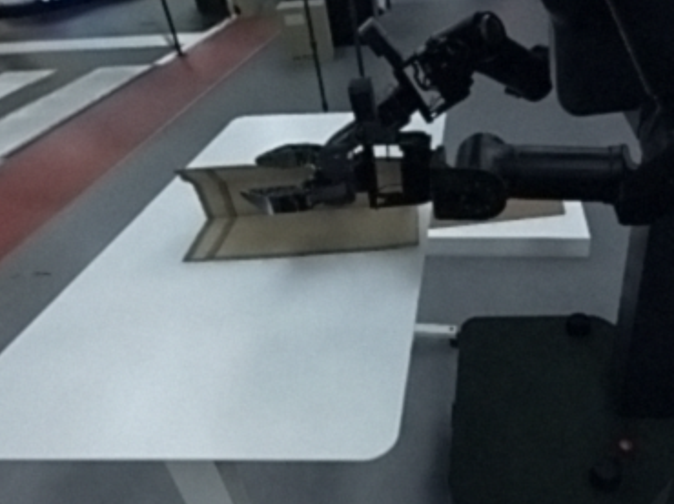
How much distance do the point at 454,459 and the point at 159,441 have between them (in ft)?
2.184

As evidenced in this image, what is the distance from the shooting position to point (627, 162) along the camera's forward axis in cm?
68.7

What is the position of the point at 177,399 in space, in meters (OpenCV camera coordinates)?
(-0.195, 0.195, 0.798)

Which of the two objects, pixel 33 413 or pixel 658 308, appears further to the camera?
pixel 658 308

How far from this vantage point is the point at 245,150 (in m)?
1.549

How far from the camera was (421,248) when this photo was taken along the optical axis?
102.3 centimetres

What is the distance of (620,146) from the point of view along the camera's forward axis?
72.9 cm

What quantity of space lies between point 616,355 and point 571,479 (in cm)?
30.3

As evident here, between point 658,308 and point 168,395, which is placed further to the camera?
point 658,308

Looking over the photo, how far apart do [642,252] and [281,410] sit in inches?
27.71

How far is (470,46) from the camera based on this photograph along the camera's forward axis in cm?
94.2

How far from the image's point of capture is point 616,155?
0.716m

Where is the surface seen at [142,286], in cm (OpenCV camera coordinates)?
(-30.7, 6.5, 105.6)

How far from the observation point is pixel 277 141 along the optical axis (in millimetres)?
1577

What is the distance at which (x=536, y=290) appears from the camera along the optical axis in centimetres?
212.8

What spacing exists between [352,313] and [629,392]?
672 millimetres
